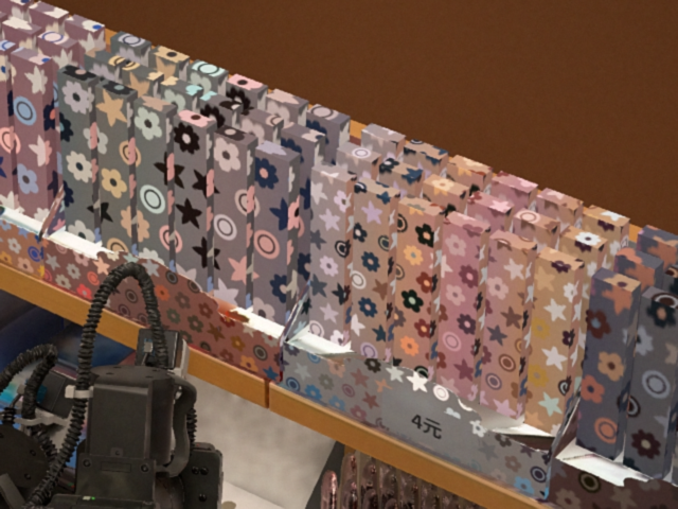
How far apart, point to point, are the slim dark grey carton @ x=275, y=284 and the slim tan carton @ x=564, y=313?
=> Somewhere around 0.23 m.
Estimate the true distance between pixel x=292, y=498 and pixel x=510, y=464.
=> Looks like 0.30 m.
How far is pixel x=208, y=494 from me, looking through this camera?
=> The camera is 1.64 m from pixel x=208, y=494.
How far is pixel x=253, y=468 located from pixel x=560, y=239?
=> roughly 0.42 m
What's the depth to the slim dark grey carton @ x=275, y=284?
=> Approximately 1.64 m.
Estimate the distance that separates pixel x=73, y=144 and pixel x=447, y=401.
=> Somewhere around 0.35 m.
